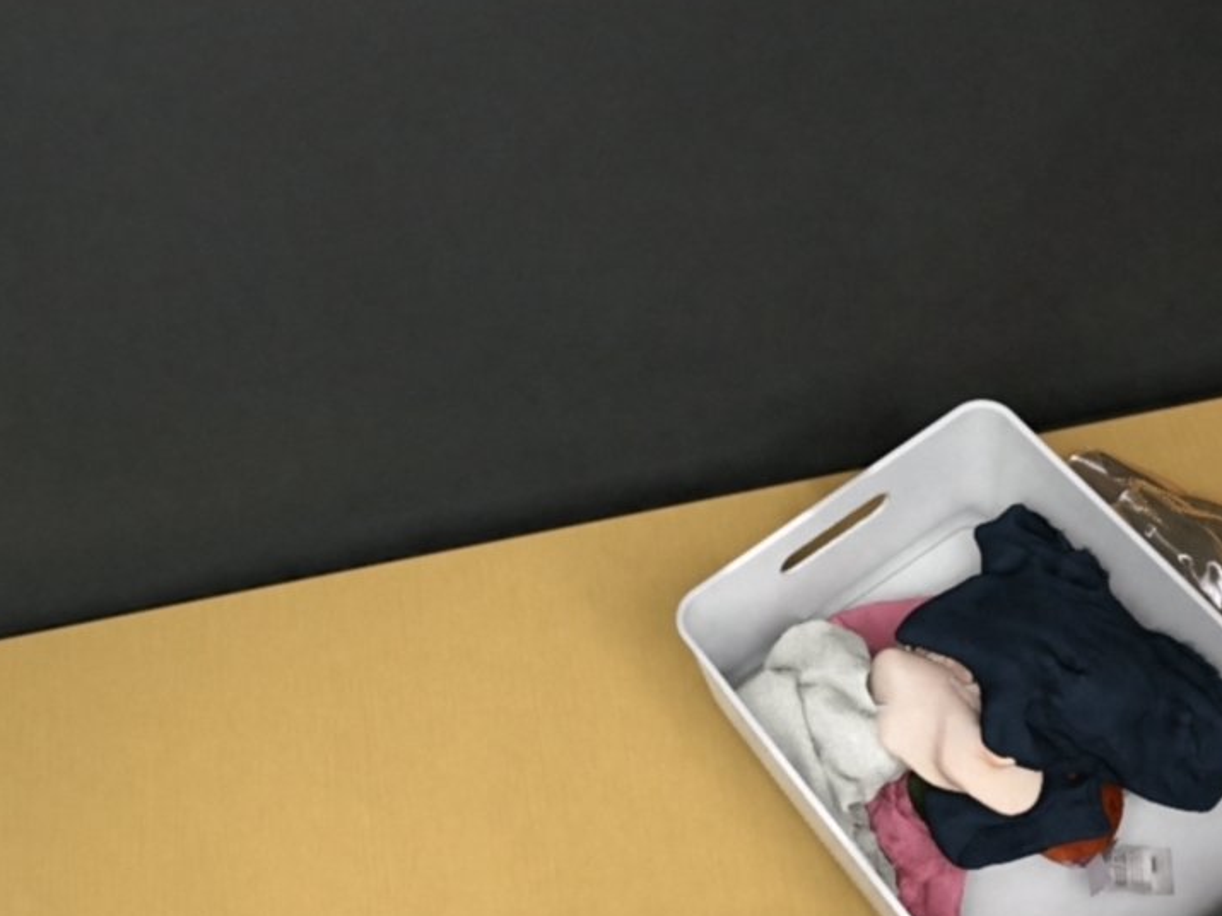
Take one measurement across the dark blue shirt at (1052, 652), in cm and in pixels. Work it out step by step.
True size ≈ 25.5 cm
Endpoints: (1014, 504), (1100, 838)
Size in the image = sqrt((1100 - 1014)^2 + (838 - 504)^2) = 345 px
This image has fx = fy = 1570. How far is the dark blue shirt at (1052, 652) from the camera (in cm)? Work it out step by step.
Depth = focal length * true size / size in the image = 1570 * 25.5 / 345 = 116.0 cm
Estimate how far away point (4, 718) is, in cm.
142.7
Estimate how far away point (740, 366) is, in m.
1.238
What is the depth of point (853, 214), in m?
1.079
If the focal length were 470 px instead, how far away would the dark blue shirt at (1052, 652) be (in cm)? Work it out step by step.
Depth = focal length * true size / size in the image = 470 * 25.5 / 345 = 34.7 cm
